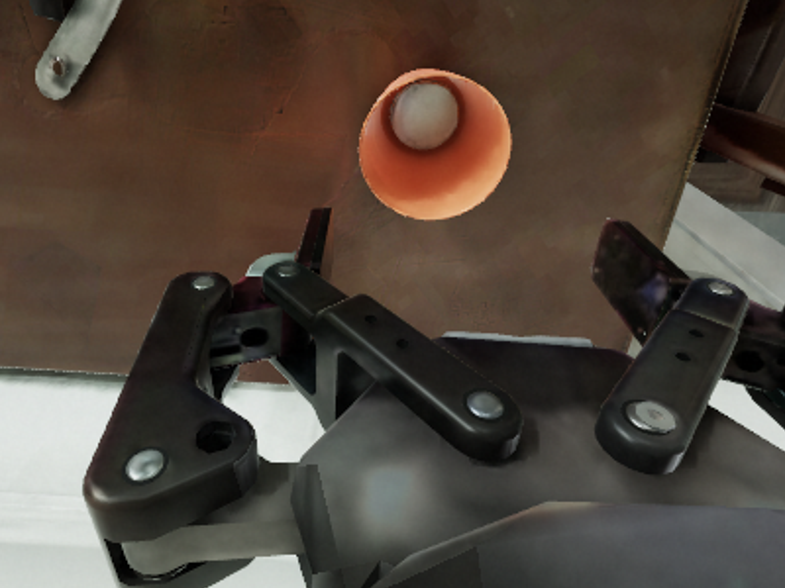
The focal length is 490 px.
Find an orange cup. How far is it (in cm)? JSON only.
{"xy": [387, 159], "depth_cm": 30.6}
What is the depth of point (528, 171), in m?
0.339
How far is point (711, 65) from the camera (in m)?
0.302
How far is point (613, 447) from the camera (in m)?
0.075
